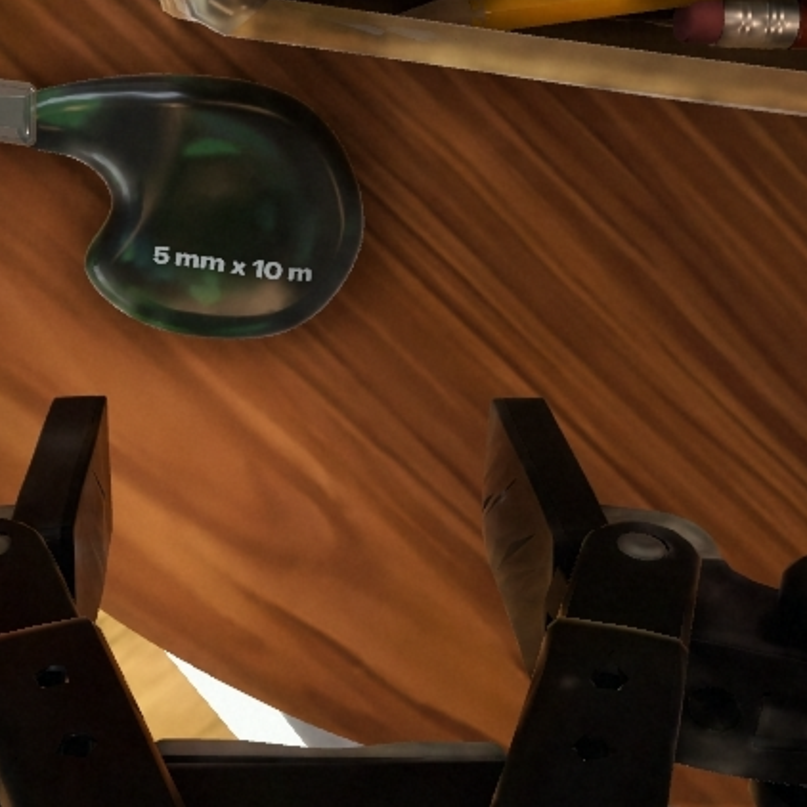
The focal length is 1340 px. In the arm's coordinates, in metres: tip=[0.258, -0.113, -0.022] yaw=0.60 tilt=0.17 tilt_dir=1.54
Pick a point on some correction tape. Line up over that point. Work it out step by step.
Correction tape: at (268, 186)
Spot straight below the gripper: (239, 321)
Error right in the image ≈ 0.005 m
Error up in the image ≈ 0.027 m
Image right, in the arm's axes = (cos(yaw), sin(yaw)) = (cos(0.60), sin(0.60)) = (0.825, 0.565)
Image up, in the arm's axes = (-sin(yaw), cos(yaw)) = (-0.565, 0.825)
Move = error right × image right + error up × image up = 0.005 × (0.825, 0.565) + 0.027 × (-0.565, 0.825) = (-0.011, 0.025) m
New position = tip + move = (0.258, -0.113) + (-0.011, 0.025) = (0.247, -0.088) m
Distance to move = √((-0.011)² + 0.025²) = 0.027 m
Already lined up (within 0.02 m)? 0.027 ≥ 0.02, so no
